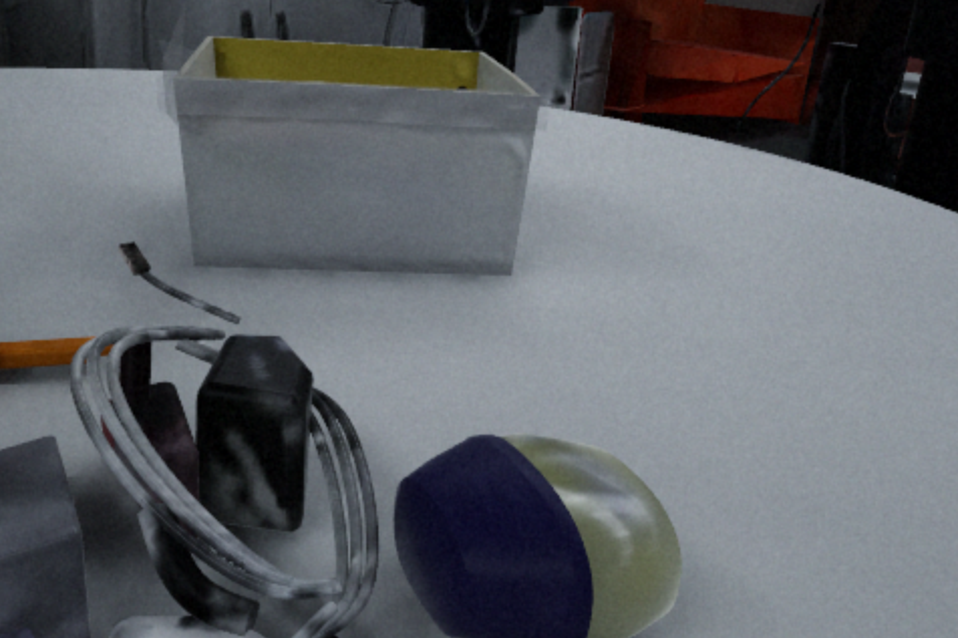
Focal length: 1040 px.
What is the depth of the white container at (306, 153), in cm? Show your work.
True size ≈ 18.4 cm
Edge pixels: (179, 134), (524, 187)
Size in pixels = sqrt((524 - 179)^2 + (187 - 134)^2) = 349 px
Depth = focal length * true size / size in pixels = 1040 * 18.4 / 349 = 54.8 cm
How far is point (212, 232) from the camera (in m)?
0.56
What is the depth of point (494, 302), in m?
0.55
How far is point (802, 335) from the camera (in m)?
0.54
